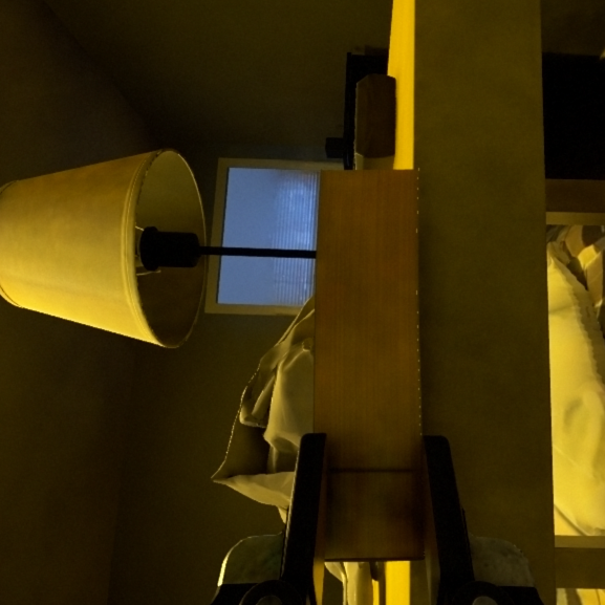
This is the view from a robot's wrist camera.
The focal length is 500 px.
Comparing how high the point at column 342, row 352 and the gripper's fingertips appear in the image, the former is higher.
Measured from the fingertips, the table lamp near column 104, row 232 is 44 centimeters away.
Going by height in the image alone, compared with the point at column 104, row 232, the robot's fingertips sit lower.
